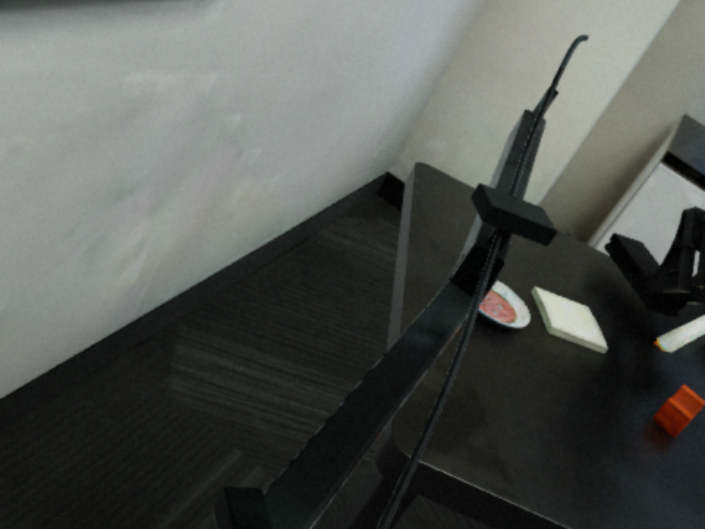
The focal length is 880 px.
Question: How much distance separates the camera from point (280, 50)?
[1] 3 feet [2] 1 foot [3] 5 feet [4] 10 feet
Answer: [3] 5 feet

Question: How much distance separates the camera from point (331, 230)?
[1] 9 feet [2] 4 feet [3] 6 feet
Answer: [1] 9 feet

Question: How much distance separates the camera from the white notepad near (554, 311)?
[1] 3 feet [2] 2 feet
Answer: [1] 3 feet

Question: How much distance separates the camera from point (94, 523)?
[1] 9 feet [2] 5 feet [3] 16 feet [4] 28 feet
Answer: [2] 5 feet

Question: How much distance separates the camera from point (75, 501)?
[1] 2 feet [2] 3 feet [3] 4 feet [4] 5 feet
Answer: [4] 5 feet

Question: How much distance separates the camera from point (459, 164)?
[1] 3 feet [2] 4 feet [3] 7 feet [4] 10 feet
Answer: [4] 10 feet

